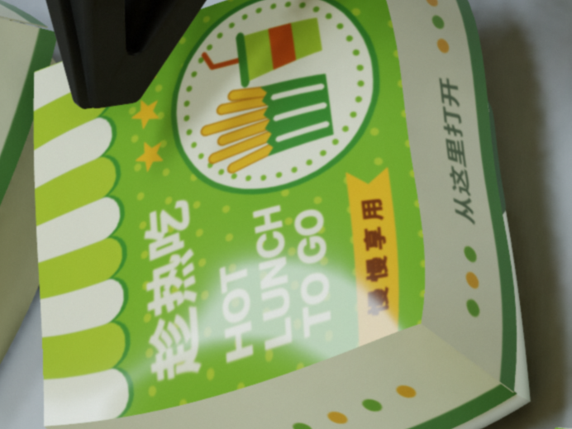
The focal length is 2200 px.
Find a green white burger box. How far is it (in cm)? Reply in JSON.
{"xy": [364, 293], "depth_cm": 50.4}
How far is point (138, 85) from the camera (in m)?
0.51
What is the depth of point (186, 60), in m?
0.55
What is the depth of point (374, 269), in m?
0.51
